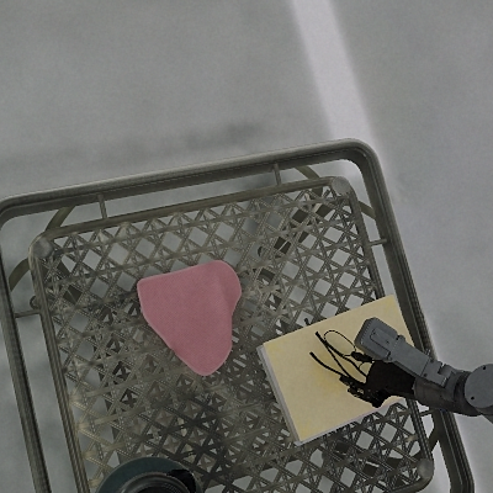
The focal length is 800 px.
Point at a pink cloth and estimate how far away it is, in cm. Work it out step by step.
Pixel: (207, 300)
Edge pixels: (183, 268), (210, 374)
Size in pixels = √((210 − 183)² + (374 − 268)²) = 109 px
Actual size ≈ 16.3 cm
Distance from the camera = focal length × actual size / size in pixels = 800 × 16.3 / 109 = 119.6 cm
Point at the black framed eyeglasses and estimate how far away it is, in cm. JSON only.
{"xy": [332, 342], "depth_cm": 119.6}
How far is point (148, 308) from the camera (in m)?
1.201
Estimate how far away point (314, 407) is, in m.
1.193
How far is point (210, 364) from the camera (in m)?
1.191
